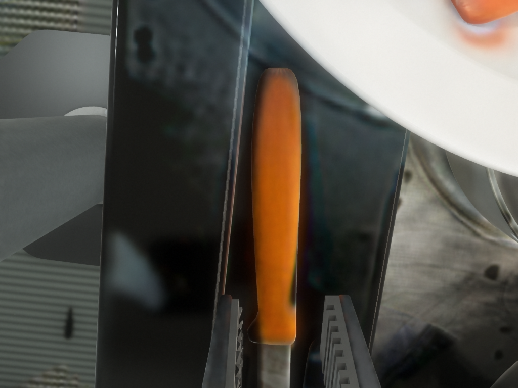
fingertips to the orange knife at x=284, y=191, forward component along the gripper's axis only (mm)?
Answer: 36
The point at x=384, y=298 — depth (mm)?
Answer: 343
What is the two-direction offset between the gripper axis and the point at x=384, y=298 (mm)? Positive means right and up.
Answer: (+87, -135)
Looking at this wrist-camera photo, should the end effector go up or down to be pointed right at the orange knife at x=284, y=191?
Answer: up
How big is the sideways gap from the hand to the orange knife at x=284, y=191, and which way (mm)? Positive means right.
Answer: +1
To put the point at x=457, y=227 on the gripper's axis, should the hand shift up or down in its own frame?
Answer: down
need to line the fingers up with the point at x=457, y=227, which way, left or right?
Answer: right
